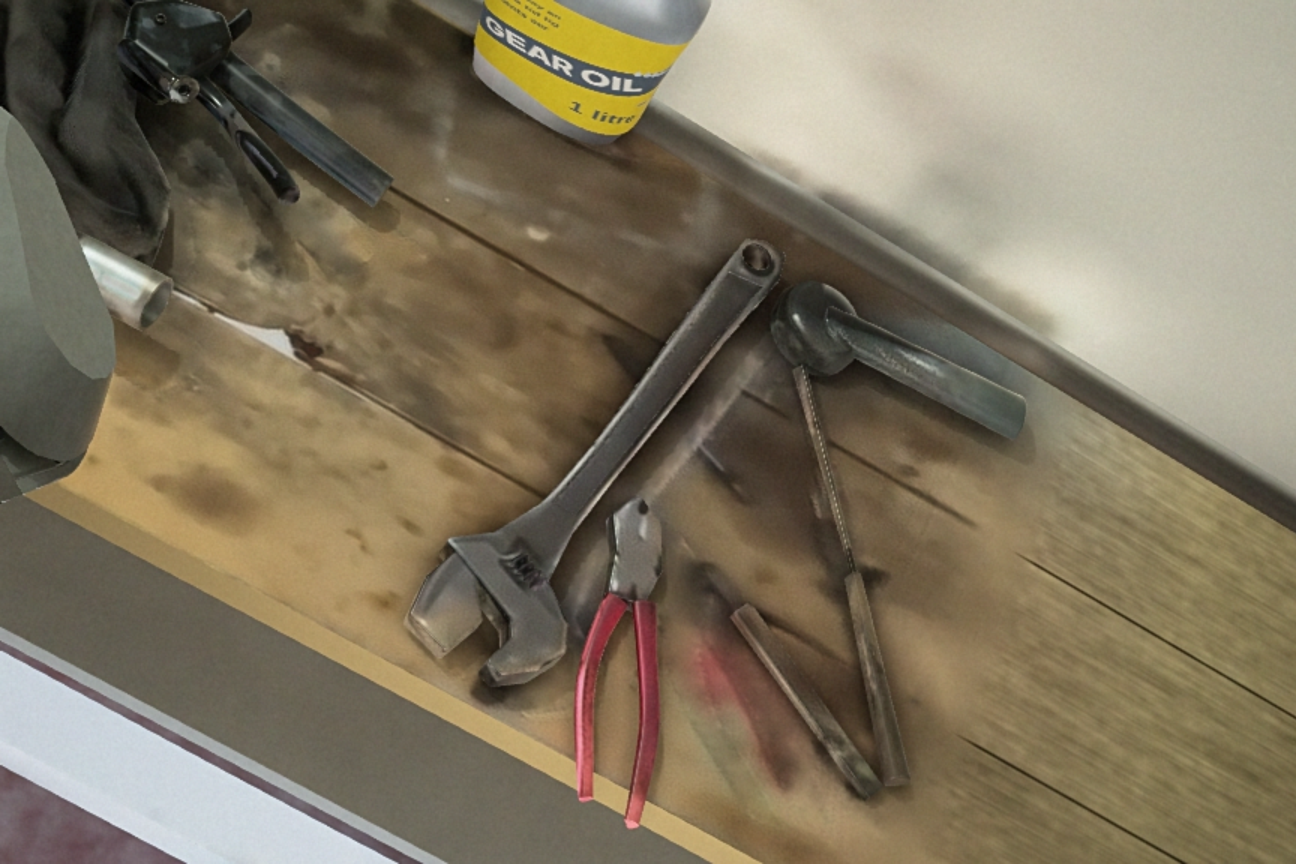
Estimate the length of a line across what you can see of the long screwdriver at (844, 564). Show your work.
Physical size ≈ 28.4 cm
Endpoints: (797, 367), (898, 785)
Apparent size = √((898 - 797)² + (785 - 367)²) = 430 px
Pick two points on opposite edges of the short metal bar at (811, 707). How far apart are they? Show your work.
Physical size ≈ 13.6 cm
Endpoints: (739, 608), (874, 794)
Apparent size = √((874 - 739)² + (794 - 608)²) = 230 px
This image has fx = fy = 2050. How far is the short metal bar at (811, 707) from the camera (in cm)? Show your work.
Depth = focal length × physical size / apparent size = 2050 × 13.6 / 230 = 121.2 cm
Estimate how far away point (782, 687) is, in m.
1.23
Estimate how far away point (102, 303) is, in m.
0.82
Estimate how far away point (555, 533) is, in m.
1.19
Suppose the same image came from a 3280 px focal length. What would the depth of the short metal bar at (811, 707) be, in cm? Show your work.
Depth = focal length × physical size / apparent size = 3280 × 13.6 / 230 = 193.9 cm
